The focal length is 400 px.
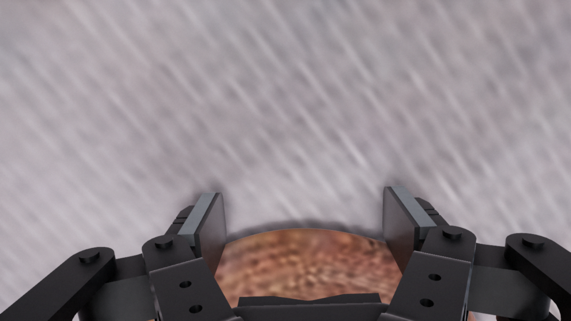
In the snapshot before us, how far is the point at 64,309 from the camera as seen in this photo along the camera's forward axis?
0.281 ft

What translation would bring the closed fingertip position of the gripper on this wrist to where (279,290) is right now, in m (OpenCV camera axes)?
(-0.009, 0.031, 0.003)

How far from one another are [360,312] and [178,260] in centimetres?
4.8

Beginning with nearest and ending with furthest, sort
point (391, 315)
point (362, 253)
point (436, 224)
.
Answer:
point (391, 315)
point (436, 224)
point (362, 253)

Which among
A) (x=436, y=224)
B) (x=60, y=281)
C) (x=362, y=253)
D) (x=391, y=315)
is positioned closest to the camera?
(x=391, y=315)

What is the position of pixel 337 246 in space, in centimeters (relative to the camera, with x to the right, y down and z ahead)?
(2.0, 3.3, 15.0)

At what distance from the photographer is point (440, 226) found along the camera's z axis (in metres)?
0.11

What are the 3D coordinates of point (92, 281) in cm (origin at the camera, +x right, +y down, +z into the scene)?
(-4.7, 2.9, 9.6)

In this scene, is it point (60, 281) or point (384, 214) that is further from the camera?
point (384, 214)

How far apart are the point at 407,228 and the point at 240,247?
0.06 metres

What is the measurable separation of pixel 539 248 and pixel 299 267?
0.08m

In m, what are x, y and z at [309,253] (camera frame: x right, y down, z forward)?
(0.009, 0.036, 0.151)

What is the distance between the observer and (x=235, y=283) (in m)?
0.16

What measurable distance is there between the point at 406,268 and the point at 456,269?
10 millimetres

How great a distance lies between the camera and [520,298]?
100 millimetres

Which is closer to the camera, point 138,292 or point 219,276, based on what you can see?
point 138,292

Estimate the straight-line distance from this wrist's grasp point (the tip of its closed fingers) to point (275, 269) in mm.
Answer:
25

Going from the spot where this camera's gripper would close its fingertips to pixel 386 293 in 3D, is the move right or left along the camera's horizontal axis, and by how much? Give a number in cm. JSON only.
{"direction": "right", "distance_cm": 3.3}

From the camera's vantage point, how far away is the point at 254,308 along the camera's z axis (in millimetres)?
83

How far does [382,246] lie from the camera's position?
0.497 feet

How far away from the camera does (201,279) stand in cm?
8.4

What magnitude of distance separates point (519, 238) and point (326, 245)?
6.6 centimetres

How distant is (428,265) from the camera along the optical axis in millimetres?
84

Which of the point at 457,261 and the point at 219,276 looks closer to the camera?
the point at 457,261

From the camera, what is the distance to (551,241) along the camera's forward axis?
101 millimetres
